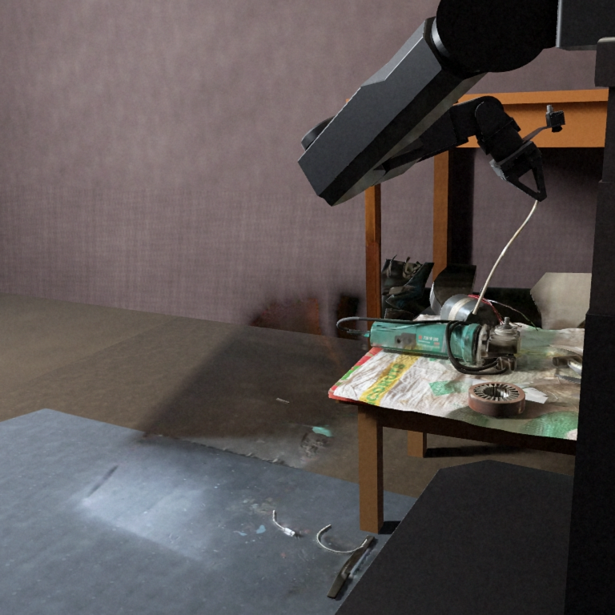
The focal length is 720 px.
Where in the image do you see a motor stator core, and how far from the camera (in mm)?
(478, 400), 1171 mm

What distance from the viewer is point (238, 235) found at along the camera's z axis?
8.647 feet

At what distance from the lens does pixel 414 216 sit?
228.8cm

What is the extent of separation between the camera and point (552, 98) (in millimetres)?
1452

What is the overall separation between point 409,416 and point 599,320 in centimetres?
65.9

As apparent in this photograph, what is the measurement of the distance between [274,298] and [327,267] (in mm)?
256

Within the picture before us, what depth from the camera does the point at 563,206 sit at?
2.063m

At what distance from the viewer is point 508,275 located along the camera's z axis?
2.191 m

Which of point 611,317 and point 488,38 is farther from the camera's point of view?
point 488,38

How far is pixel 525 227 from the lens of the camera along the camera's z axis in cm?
213.0

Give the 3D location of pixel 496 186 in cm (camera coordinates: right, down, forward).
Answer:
(55.9, -36.0, 214.0)

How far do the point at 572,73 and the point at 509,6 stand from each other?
4.501 ft

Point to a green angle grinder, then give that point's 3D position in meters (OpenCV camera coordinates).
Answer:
[492,342], at (0.347, 0.066, 1.359)

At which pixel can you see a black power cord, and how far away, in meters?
[504,362], 1.353 meters

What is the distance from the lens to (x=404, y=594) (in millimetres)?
833

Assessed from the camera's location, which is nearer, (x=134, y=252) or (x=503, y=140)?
(x=503, y=140)

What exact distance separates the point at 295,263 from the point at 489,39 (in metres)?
1.791

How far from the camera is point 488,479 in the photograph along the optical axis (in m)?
1.078

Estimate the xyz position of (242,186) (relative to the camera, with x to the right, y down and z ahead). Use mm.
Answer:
(-233, -432, 2572)
